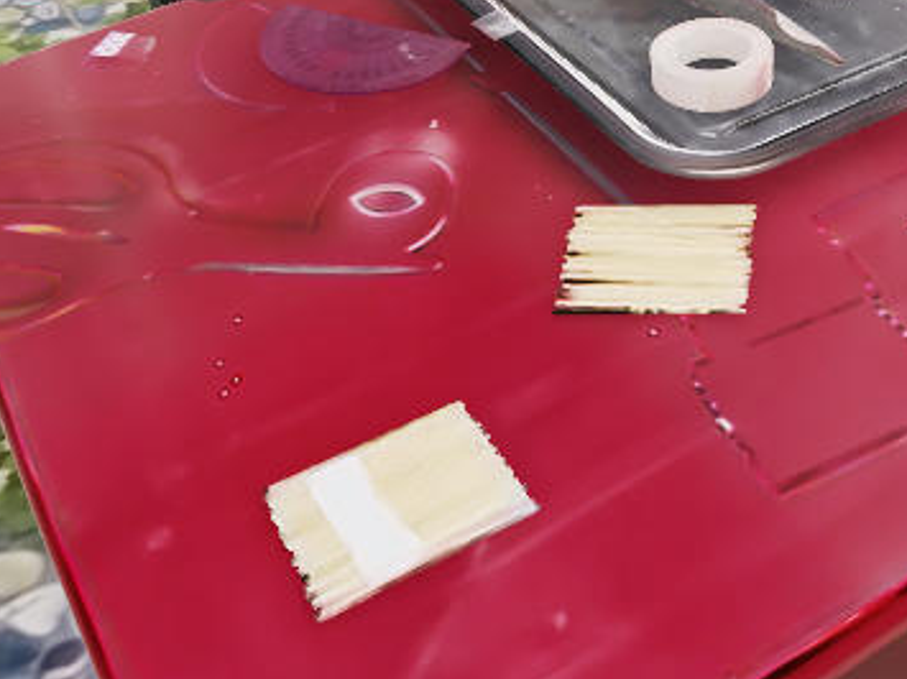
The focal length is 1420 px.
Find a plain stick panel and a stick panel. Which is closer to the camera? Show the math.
Plain stick panel: at (637, 253), depth ~ 50.2 cm
Stick panel: at (394, 532), depth ~ 41.1 cm
Compare the depths: 41.1 < 50.2
Closer: stick panel
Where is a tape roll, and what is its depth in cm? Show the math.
Position in the image: (678, 90)
Endpoints: (652, 65), (770, 65)
Size in pixels = 770 - 652 = 118 px
Physical size ~ 4.7 cm
Depth = focal length * physical size / size in pixels = 1420 * 4.7 / 118 = 56.6 cm
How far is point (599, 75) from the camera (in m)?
0.598
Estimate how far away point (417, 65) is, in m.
0.617
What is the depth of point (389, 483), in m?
0.427
